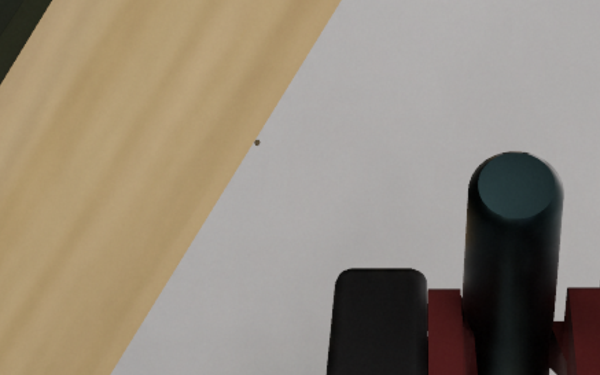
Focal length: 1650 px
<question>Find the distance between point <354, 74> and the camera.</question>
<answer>15.7 in</answer>
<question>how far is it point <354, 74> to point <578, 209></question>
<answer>2.7 in</answer>
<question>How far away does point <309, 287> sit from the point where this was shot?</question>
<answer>15.4 in</answer>
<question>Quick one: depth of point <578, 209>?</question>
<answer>14.3 in</answer>
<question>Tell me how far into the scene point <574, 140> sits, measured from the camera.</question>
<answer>14.4 in</answer>
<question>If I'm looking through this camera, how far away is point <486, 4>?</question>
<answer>15.2 in</answer>
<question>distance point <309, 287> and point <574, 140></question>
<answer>2.8 in</answer>
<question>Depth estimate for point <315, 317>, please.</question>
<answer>15.3 in</answer>
